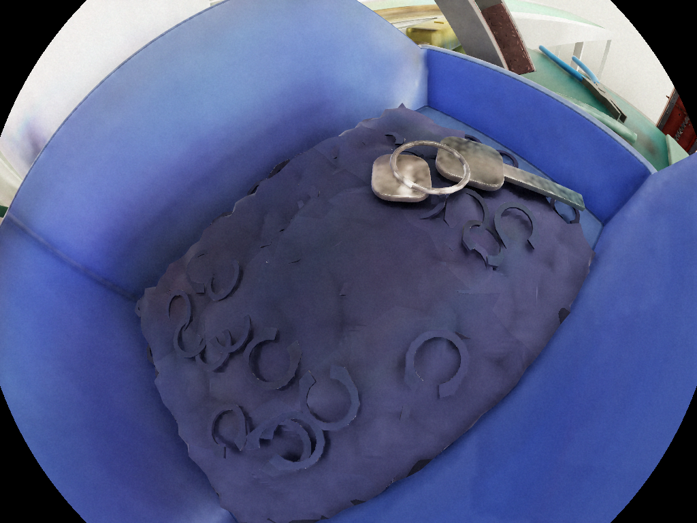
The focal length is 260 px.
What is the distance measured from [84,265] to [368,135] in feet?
0.417

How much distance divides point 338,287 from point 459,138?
6.9cm

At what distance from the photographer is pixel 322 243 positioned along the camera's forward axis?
0.238 feet

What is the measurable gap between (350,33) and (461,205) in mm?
78

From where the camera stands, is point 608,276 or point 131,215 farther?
point 131,215

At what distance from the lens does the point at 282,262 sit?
7.2 centimetres

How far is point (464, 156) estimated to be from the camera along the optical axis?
7.5 cm

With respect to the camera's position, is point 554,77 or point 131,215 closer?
point 131,215

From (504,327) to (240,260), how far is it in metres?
0.081

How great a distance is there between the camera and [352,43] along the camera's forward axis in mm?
74

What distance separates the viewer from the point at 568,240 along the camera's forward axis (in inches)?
2.56

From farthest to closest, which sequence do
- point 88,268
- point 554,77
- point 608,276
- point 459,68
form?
point 554,77 > point 459,68 > point 88,268 > point 608,276

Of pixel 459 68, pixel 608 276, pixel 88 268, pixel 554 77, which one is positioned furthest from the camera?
pixel 554 77

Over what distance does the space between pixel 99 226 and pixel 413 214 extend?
10.9 centimetres

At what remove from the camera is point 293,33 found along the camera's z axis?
0.060 meters

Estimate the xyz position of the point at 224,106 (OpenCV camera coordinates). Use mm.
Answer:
(-41, -52, 67)

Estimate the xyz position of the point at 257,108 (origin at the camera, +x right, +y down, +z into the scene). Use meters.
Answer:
(-0.032, -0.054, 0.075)

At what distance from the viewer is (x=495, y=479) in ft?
0.076

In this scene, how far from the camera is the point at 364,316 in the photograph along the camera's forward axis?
0.061 m

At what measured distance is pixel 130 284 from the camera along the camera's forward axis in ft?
0.273

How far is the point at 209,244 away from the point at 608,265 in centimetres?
12.9

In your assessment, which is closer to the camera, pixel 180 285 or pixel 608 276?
pixel 608 276

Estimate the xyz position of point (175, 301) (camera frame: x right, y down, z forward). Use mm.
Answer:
(-63, 14, 77)
